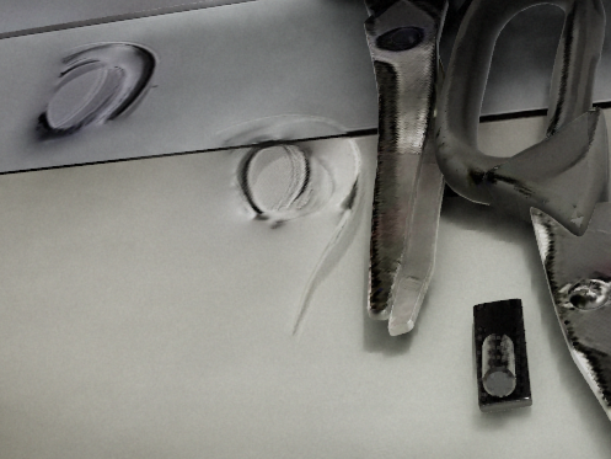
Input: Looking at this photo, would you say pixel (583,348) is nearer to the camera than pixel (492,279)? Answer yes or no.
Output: yes
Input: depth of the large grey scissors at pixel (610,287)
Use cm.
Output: 17.7 cm
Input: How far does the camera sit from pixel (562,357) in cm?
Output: 17.7 cm
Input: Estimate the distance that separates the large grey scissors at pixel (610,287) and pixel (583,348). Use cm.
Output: 1.6 cm
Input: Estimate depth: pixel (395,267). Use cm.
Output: 19.3 cm
